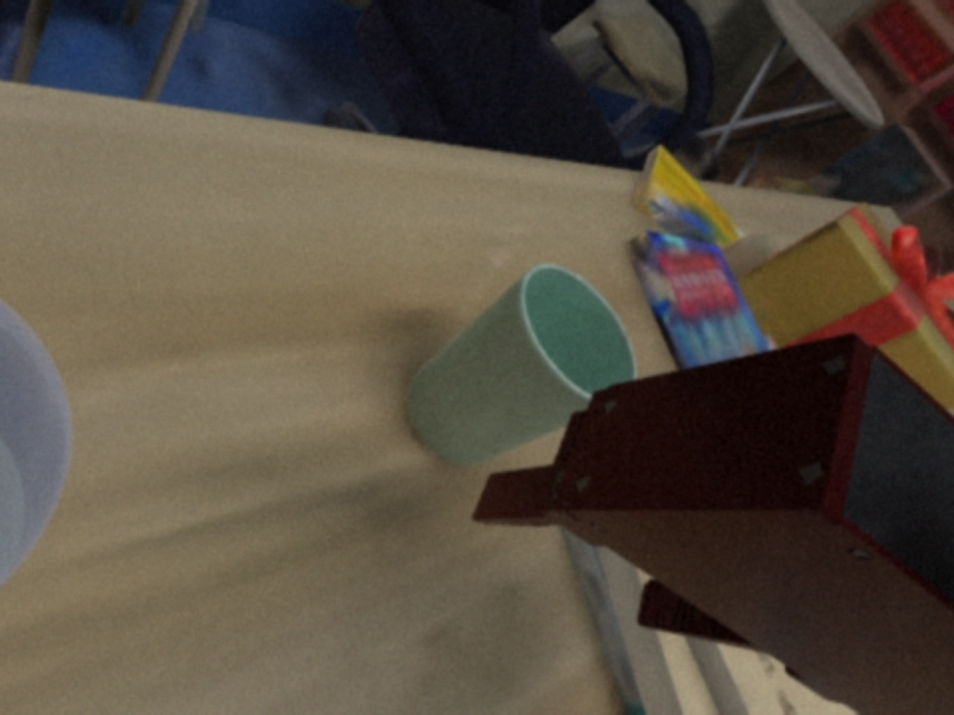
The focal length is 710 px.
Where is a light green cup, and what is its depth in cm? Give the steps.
Position in the image: (563, 354)
Endpoints: (419, 435), (608, 305)
Span in pixels = sqrt((608 - 419)**2 + (435 - 305)**2) = 229 px
Real span ~ 12.2 cm
Distance from the camera = focal length * real span / span in pixels = 710 * 12.2 / 229 = 37.8 cm
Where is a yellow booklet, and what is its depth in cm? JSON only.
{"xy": [660, 177], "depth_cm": 75.0}
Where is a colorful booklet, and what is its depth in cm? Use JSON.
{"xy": [718, 328], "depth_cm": 63.3}
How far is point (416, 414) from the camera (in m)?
0.391
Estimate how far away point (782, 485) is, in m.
0.149
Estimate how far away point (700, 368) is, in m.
0.191
